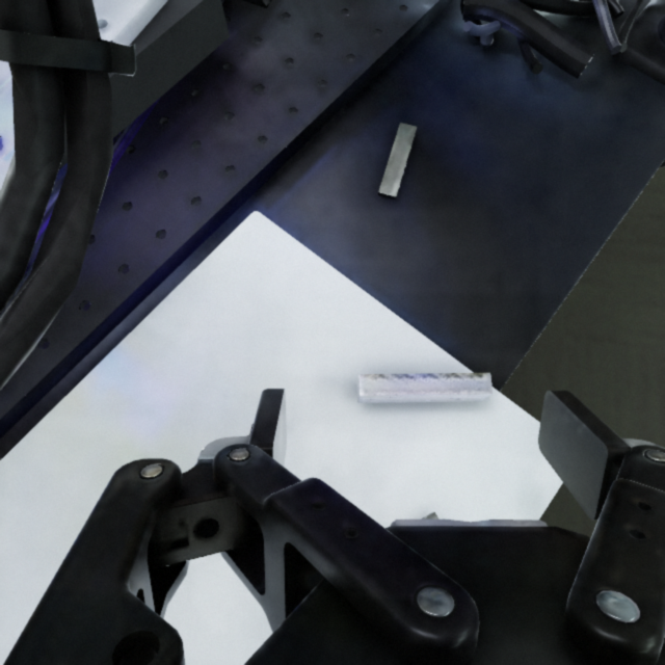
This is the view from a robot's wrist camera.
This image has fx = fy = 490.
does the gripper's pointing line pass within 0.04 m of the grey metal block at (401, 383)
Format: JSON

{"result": true}

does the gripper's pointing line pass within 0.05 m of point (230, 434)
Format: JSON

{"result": false}

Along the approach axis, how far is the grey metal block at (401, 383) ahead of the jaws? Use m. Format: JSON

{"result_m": 0.046}

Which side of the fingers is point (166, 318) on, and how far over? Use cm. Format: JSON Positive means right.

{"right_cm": -10.8}

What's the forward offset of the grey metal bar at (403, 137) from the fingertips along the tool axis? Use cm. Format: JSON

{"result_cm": 14.6}

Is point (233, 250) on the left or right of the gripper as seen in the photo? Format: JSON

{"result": "left"}

